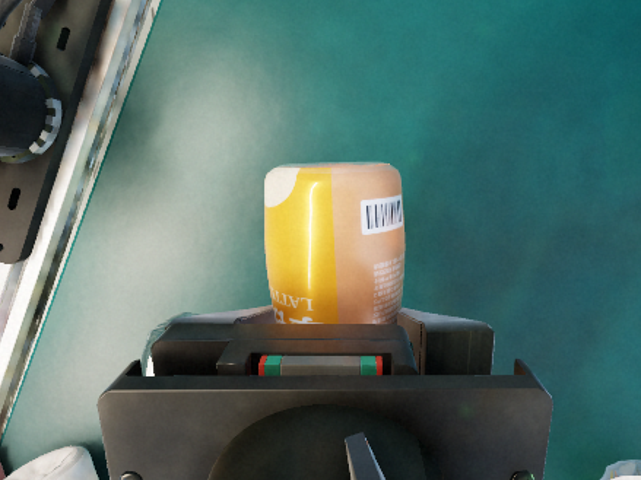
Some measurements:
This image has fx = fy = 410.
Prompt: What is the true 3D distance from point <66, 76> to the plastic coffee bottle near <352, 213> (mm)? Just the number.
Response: 242

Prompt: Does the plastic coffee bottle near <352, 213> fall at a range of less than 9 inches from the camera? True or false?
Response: True

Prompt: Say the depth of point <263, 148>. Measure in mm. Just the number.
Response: 285

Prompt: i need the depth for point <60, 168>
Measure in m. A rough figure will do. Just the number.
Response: 0.30

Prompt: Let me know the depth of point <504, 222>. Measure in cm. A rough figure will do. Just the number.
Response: 28

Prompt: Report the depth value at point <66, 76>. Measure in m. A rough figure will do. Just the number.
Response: 0.28

